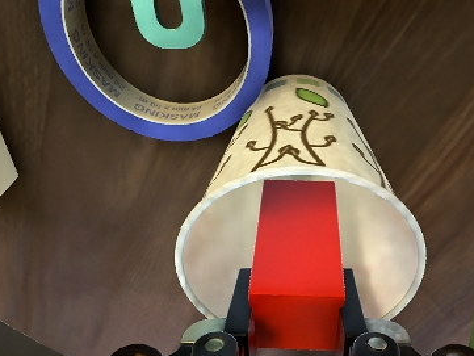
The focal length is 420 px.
(1) What is the real-world size of the red block located at x=300, y=242 at its longest? (in cm) Digits only.
Solution: 6.4
(2) How wide does the red block located at x=300, y=242 measure? (in cm) Digits only.
Solution: 2.8
(3) Compare the teal measuring scoop located at x=191, y=26 with the blue tape roll located at x=160, y=114: which one is closer to the camera?
Solution: teal measuring scoop
